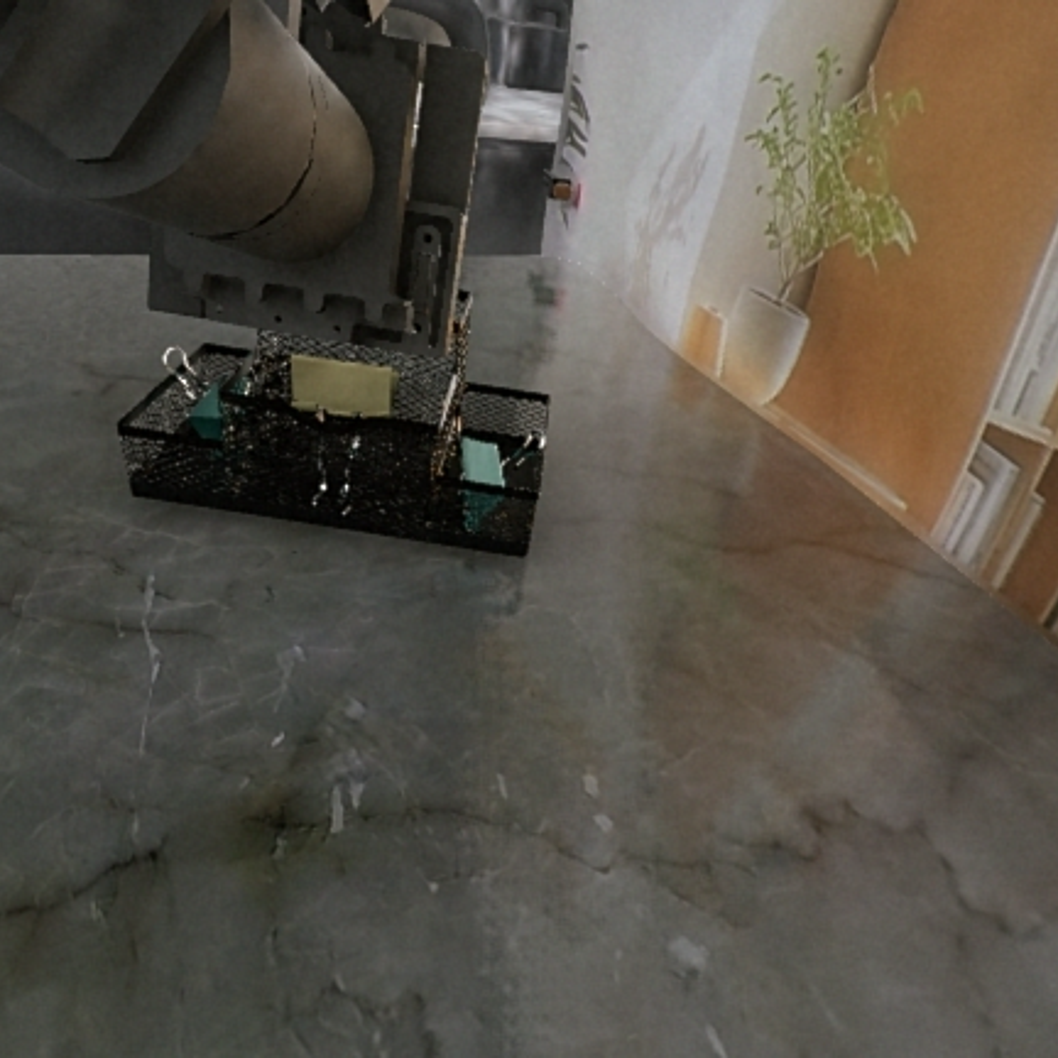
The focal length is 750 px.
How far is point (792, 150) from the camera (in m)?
0.490
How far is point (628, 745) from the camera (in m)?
0.299
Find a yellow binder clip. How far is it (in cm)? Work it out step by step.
Pixel: (319, 375)
Edge pixels: (291, 385), (393, 398)
Size in pixels = sqrt((393 - 291)^2 + (398 - 385)^2) = 103 px
Real size ≈ 5.1 cm
Distance from the camera = focal length * real size / size in pixels = 750 * 5.1 / 103 = 37.1 cm
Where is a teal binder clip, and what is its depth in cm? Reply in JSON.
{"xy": [491, 471], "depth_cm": 38.9}
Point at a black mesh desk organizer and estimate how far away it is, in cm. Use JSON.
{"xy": [437, 464], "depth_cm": 36.6}
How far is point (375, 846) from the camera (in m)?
0.252
